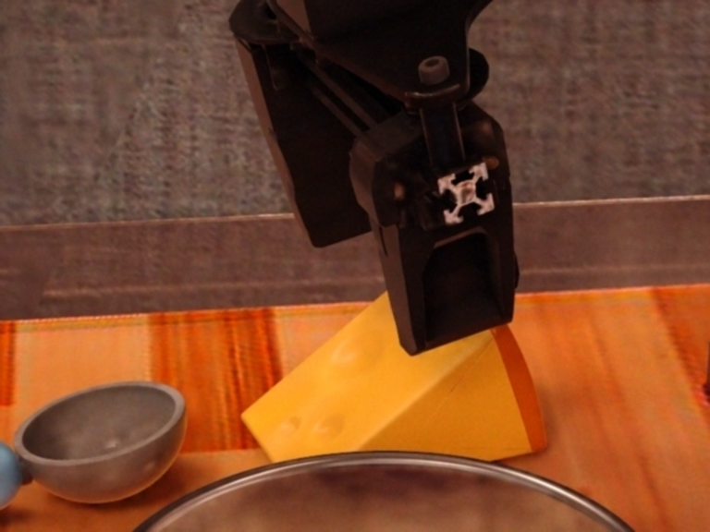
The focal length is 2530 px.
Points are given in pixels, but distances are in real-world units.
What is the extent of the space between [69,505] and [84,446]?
16 mm

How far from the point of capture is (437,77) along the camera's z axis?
18.11 inches

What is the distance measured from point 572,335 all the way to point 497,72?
94 mm

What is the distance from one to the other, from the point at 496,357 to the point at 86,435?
0.295 feet

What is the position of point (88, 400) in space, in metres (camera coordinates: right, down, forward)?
(-0.057, 0.029, 0.544)

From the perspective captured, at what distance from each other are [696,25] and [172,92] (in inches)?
5.42

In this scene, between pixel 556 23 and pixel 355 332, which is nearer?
pixel 355 332

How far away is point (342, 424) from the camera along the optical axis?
1.761 feet

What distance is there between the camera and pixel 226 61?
65.1 centimetres

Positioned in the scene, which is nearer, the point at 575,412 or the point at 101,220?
the point at 575,412

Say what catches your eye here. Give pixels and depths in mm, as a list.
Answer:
- scoop spoon (98,440): 543 mm

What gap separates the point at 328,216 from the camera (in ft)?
1.808

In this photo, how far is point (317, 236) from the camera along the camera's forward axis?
0.552m

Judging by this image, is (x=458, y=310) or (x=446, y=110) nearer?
(x=446, y=110)

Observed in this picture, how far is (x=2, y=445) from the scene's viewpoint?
20.36 inches

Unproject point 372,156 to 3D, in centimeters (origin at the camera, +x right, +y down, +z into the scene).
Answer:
(0.3, -2.1, 47.3)

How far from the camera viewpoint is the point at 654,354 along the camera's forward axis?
586 millimetres

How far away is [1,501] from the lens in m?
0.514
